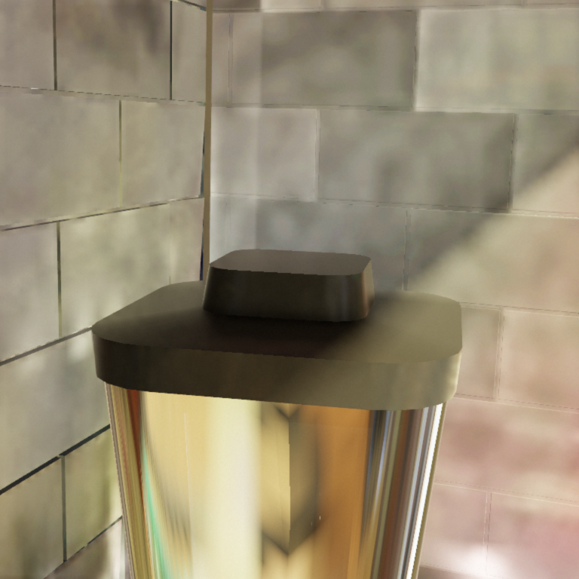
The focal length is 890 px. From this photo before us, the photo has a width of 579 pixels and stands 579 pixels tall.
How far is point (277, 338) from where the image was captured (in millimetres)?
260

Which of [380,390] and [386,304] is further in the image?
[386,304]

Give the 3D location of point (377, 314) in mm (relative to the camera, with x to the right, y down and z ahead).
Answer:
(28, 8, 289)

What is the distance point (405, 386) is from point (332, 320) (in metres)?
0.038

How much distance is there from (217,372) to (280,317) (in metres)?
0.034

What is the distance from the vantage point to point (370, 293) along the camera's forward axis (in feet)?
0.983

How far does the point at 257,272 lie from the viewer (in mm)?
277

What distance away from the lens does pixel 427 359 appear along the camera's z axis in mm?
247

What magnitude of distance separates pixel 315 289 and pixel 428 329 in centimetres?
3.8

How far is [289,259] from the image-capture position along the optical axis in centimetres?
30.3

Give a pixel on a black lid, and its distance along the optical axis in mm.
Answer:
(282, 330), 266 mm

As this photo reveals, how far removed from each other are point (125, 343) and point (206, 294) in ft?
0.125

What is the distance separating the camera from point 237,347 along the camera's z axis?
25.3 cm

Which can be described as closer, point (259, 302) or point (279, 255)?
point (259, 302)

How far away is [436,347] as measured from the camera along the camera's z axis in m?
0.258

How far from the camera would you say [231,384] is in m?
0.252

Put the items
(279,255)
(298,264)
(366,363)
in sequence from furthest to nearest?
(279,255), (298,264), (366,363)

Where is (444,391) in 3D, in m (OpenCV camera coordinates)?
(0.044, 0.029, 0.254)
